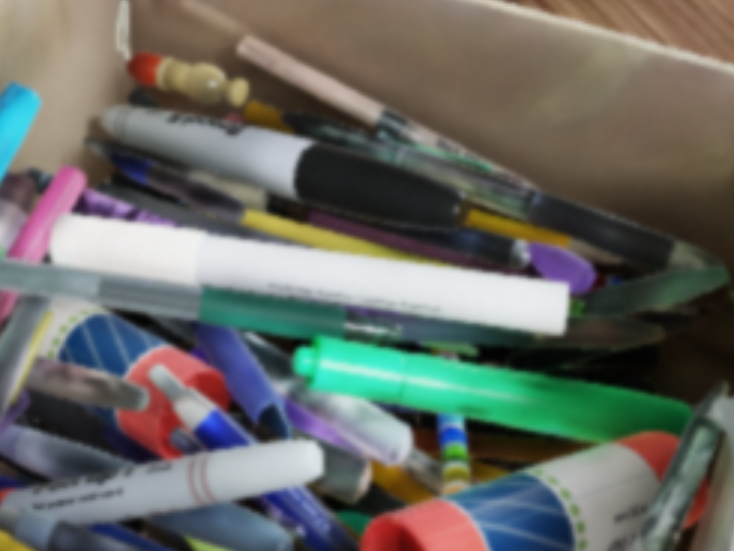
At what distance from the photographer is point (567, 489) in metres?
0.279

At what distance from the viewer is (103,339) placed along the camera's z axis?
1.015 feet

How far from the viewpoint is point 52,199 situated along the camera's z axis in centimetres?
32.9

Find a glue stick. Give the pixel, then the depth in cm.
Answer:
(423, 543), 24.9 cm

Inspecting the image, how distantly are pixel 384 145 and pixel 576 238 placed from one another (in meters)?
0.063

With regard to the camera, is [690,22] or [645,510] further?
[690,22]

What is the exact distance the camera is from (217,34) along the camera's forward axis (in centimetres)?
37.1

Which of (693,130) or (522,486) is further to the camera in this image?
(693,130)

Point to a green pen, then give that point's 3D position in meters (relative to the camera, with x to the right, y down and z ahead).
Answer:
[232, 312], at (-0.037, 0.010, 0.310)

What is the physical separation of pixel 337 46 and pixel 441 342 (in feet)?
0.325

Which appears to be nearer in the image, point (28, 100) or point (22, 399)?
point (22, 399)

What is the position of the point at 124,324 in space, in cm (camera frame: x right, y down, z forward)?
(-6.9, 1.4, 31.7)

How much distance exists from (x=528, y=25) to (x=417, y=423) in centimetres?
11.7

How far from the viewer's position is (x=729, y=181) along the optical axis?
1.055ft

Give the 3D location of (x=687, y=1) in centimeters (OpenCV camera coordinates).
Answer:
(13.5, -11.7, 48.9)

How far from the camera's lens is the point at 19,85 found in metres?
0.334

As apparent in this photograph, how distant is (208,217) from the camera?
1.133 ft

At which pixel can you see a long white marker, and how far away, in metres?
(411,294), 0.312 metres

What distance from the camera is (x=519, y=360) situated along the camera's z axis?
0.331 m

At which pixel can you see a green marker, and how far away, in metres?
(576, 405), 0.321 metres

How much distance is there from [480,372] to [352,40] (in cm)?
10.9
